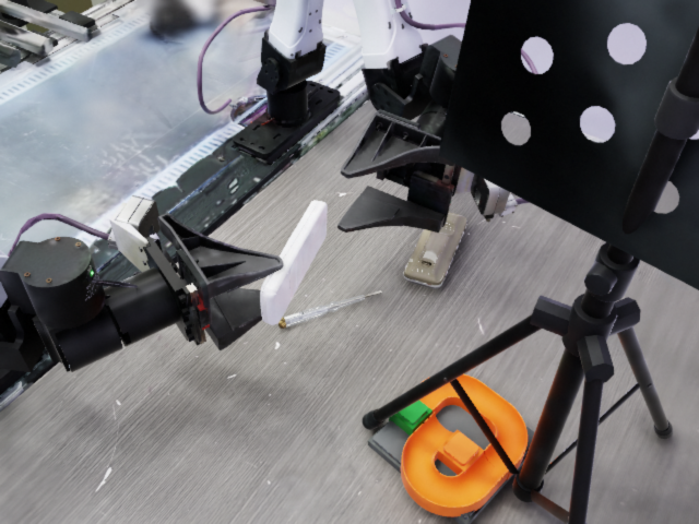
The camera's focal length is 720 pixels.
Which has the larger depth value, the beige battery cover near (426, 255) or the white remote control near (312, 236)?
The beige battery cover.

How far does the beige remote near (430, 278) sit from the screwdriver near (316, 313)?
15 cm.

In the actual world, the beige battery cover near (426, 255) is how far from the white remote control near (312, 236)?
23 cm.

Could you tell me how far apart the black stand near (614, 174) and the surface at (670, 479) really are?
44 cm.

